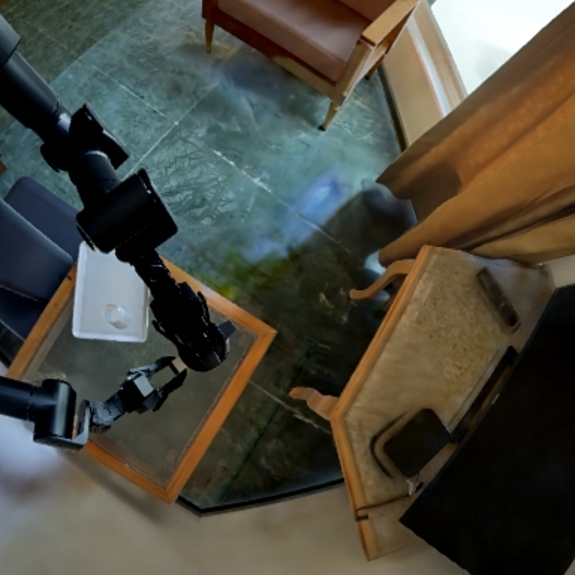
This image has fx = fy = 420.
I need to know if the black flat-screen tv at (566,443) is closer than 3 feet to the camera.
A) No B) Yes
B

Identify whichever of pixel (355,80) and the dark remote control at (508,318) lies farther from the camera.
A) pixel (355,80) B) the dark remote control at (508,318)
A

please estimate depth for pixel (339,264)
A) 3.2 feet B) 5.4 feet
B

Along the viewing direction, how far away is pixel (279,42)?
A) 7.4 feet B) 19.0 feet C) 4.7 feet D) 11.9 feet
C

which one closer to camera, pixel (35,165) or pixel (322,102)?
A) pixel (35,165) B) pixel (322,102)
A

